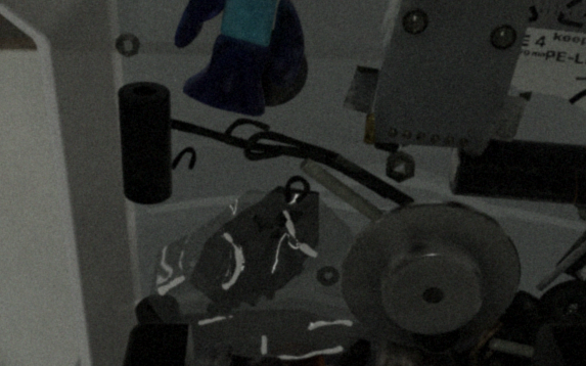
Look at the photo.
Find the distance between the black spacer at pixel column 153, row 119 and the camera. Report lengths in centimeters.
roughly 18.4 cm
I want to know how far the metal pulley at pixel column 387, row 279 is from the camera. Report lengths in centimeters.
roughly 19.5 cm
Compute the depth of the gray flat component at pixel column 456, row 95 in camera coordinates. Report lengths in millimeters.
roughly 174 mm
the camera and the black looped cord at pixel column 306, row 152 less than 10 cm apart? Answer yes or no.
no
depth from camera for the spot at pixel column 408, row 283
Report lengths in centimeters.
roughly 19.6 cm
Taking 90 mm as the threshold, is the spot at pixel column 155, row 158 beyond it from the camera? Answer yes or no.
yes
